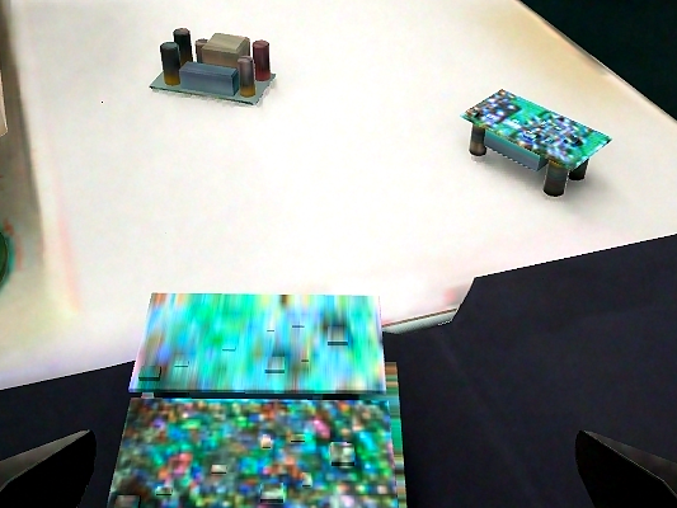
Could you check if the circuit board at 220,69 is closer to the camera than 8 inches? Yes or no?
no
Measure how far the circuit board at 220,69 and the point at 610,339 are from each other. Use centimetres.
25.2 centimetres
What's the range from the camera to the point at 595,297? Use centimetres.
28.6 centimetres
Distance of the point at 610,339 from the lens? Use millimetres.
271 millimetres
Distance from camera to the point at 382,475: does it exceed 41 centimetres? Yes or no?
no
